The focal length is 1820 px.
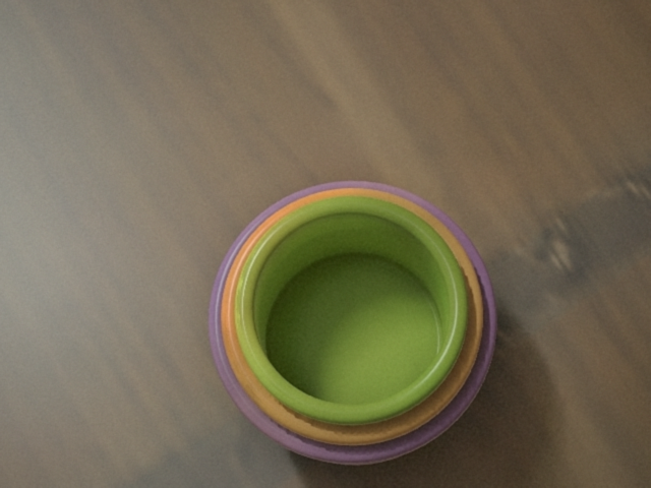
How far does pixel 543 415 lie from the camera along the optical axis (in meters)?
0.426

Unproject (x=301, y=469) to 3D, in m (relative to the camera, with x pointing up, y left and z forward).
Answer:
(-0.053, 0.006, 0.425)

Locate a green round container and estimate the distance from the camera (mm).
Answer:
[345,265], 424 mm

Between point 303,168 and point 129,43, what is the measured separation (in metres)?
0.055

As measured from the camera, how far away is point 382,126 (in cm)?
44.6

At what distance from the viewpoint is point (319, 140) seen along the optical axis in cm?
44.6

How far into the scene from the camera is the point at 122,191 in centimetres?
44.4

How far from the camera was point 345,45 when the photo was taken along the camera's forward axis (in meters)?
0.452

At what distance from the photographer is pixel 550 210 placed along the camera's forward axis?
0.439 meters

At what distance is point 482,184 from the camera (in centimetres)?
44.1

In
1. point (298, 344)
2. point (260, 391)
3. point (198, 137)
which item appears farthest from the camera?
point (198, 137)

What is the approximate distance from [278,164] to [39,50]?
67 mm

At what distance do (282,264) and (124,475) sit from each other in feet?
0.213

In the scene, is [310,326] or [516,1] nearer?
[310,326]

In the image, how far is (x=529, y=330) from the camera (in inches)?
16.98

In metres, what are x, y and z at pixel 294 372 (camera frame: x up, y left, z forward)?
(-0.030, 0.007, 0.418)

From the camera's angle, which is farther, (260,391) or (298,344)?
(298,344)

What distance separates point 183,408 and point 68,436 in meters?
0.028
